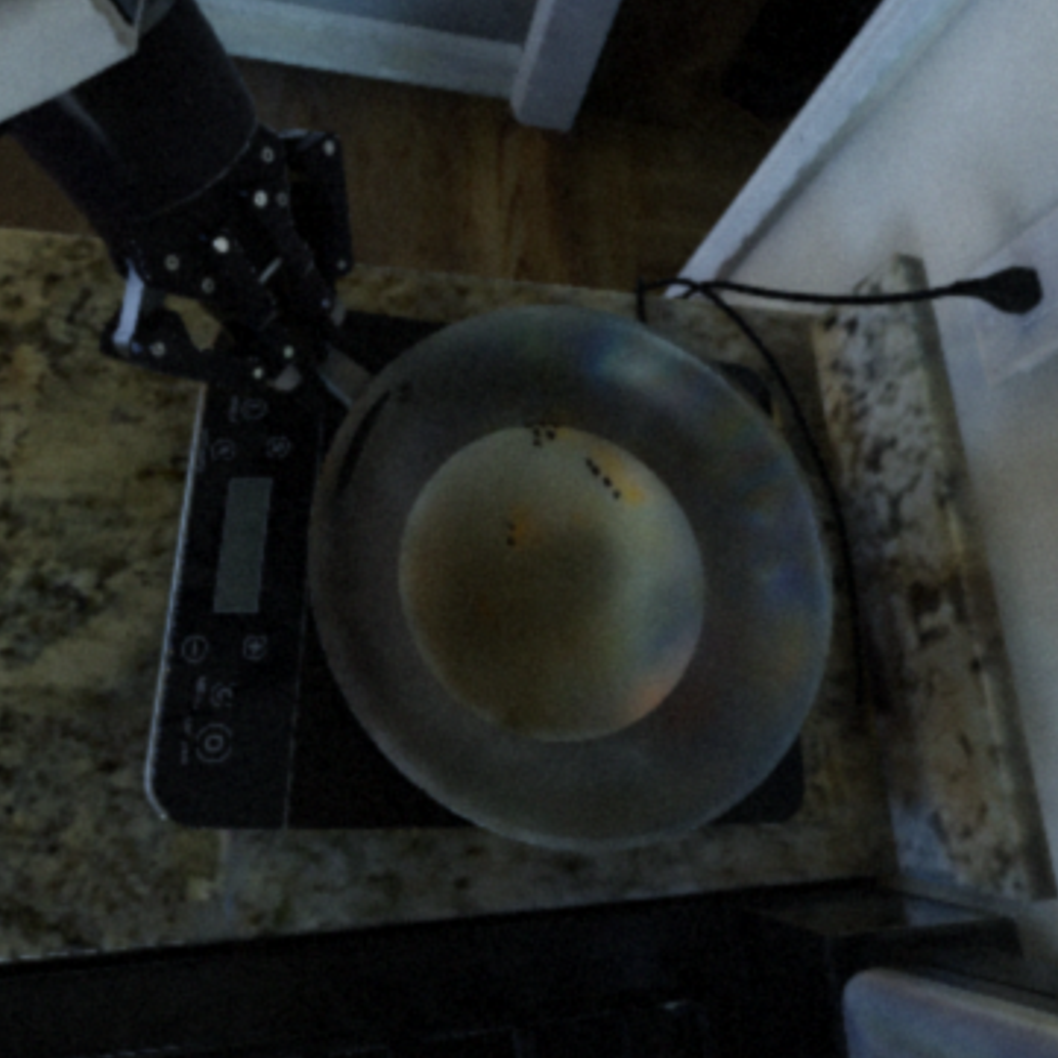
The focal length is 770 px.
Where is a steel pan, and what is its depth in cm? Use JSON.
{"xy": [655, 540], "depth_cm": 44.4}
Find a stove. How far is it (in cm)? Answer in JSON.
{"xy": [291, 1050], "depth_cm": 39.5}
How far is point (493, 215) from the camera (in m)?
1.669
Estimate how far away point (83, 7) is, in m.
0.171
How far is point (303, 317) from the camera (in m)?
0.357
